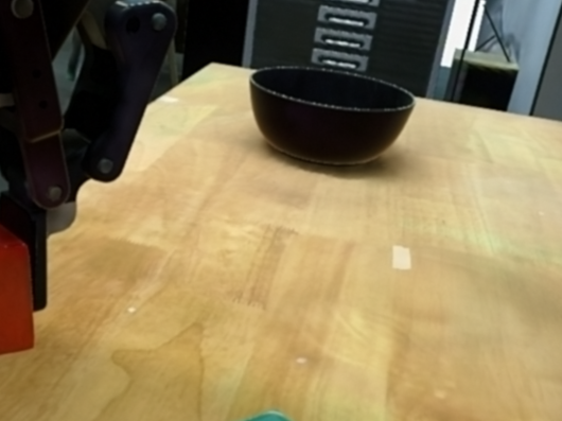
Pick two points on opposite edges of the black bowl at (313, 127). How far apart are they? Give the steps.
Real span ≈ 15.1 cm
Edge pixels: (251, 105), (402, 130)
Span in pixels = sqrt((402 - 251)^2 + (130 - 105)^2) = 153 px
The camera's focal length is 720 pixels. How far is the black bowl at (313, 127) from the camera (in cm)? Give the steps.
Depth = focal length * real span / span in pixels = 720 * 15.1 / 153 = 71.1 cm
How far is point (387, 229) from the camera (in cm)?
59.2
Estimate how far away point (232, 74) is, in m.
1.047
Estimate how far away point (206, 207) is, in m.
0.589
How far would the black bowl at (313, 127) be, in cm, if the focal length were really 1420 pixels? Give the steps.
Depth = focal length * real span / span in pixels = 1420 * 15.1 / 153 = 140.1 cm
